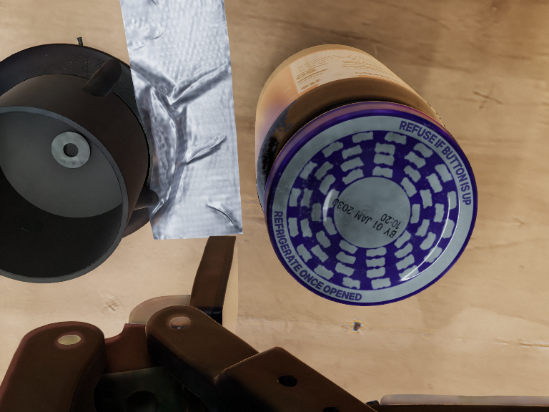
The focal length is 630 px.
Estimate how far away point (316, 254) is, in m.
0.200
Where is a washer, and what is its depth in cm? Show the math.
Position in the image: (61, 155)
Edge pixels: (56, 135), (85, 163)
Apparent size = sqrt((85 - 56)^2 + (163 - 135)^2) = 40 px
Physical size ≈ 1.9 cm
Distance from the camera = focal length * physical size / apparent size = 630 * 1.9 / 40 = 29.9 cm
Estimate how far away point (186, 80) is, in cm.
30.7
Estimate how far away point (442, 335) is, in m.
0.365
